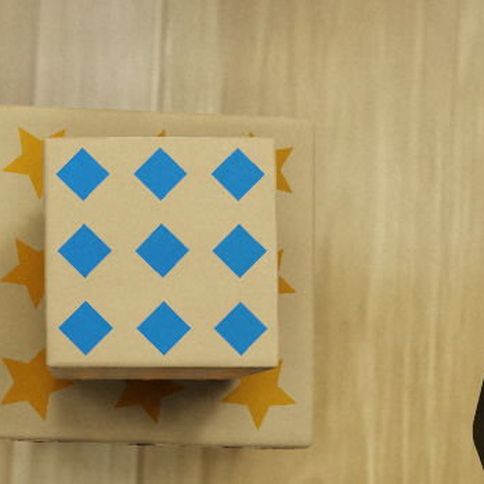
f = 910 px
Find the true width of the small patterned cube at pixel (115, 228).
2.9 centimetres
At what distance from the camera does the small patterned cube at pixel (115, 228) appear?
11.5 centimetres
